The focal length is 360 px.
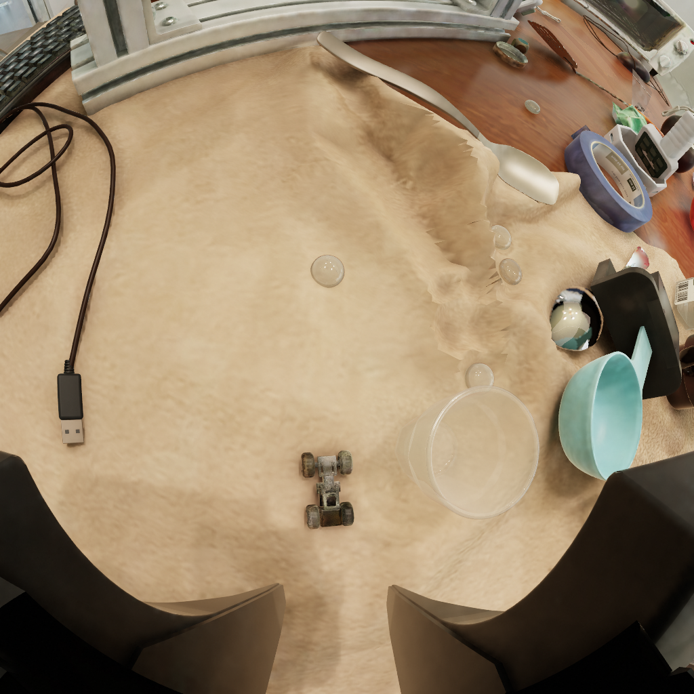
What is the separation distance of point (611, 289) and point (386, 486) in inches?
7.34

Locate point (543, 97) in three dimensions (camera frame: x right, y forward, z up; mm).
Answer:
(219, 289, 278)

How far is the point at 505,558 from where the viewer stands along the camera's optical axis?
175 millimetres

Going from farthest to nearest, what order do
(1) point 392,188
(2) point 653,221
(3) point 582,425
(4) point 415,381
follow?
(2) point 653,221 → (1) point 392,188 → (4) point 415,381 → (3) point 582,425

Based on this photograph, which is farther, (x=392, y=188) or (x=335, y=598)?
(x=392, y=188)

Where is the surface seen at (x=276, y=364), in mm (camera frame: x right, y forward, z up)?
(-34, 170, -8)

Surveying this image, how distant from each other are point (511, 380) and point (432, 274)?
0.075 metres

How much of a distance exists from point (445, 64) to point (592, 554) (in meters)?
0.388

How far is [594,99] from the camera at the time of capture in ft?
1.072

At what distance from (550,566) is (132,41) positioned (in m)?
0.445

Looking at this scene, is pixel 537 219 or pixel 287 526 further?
pixel 537 219

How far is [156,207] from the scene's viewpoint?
0.568 ft

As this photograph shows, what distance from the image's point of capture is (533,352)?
18.4 cm

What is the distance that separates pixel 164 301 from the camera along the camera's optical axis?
6.55 inches

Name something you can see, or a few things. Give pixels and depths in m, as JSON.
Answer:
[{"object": "silver spoon", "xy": [544, 182], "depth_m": 0.224}, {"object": "light blue measuring cup", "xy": [645, 351], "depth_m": 0.175}, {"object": "small toy buggy", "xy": [331, 500], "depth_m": 0.158}, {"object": "clear cup", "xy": [495, 451], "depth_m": 0.150}, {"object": "usb cable", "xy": [68, 410], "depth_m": 0.141}]

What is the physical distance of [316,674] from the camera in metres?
0.140

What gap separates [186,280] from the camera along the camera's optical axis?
171 millimetres

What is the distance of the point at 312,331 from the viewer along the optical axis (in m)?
0.174
